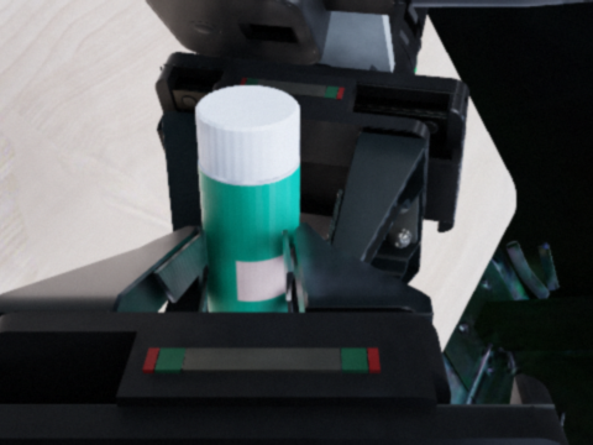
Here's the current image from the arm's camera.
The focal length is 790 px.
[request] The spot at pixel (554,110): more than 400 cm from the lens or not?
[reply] No.
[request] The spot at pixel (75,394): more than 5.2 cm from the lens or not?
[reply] Yes.
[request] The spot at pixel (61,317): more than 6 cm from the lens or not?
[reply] Yes.
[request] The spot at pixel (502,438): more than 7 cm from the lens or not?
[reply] Yes.
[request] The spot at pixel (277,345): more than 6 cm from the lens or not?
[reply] Yes.
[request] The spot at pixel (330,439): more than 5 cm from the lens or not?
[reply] Yes.
